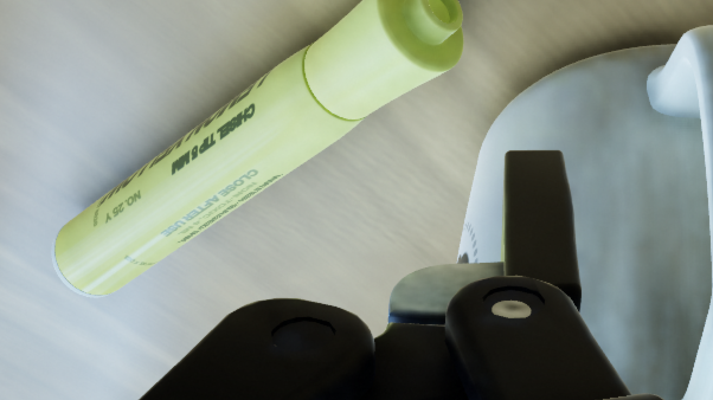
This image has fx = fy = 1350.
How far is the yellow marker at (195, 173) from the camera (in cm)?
26.1
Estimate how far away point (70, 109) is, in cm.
26.9
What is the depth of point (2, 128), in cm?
27.5
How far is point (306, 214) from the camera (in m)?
0.296
